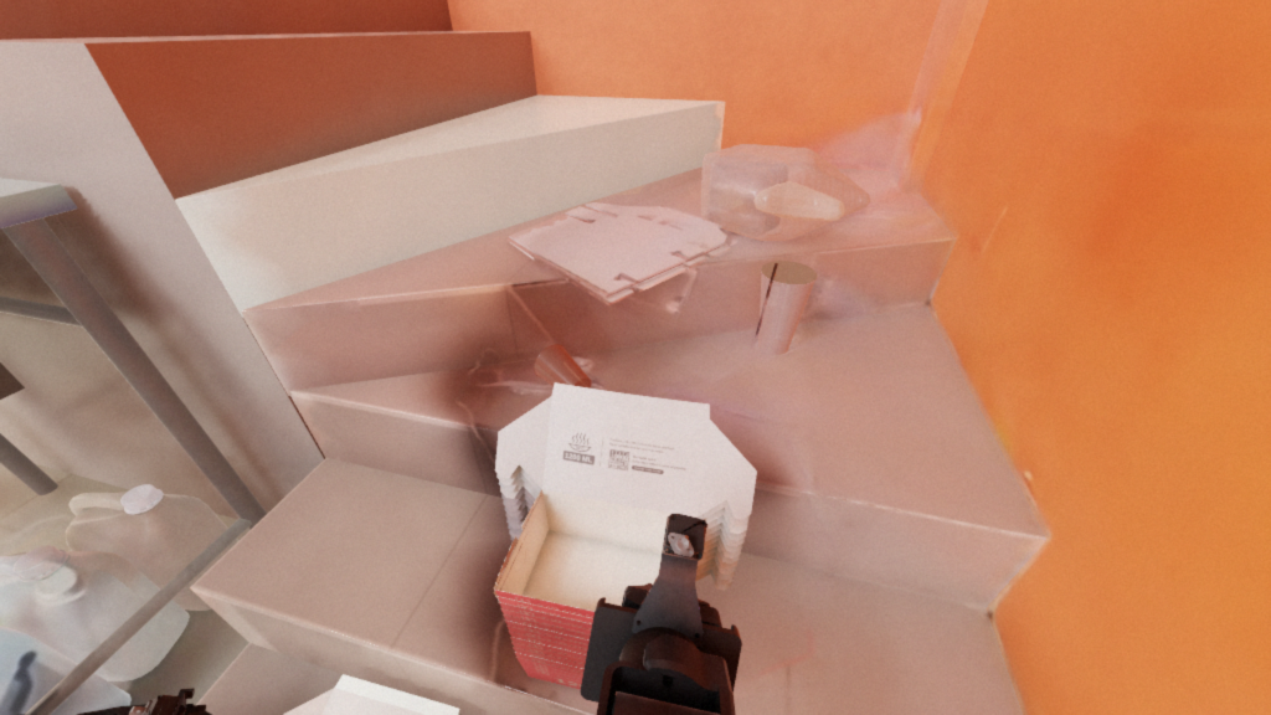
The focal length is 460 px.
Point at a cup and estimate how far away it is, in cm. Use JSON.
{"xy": [781, 301], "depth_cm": 76.0}
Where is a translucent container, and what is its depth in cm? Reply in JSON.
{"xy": [772, 194], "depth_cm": 70.2}
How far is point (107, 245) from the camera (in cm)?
65.3
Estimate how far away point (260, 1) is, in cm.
85.8
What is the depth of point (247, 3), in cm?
83.8
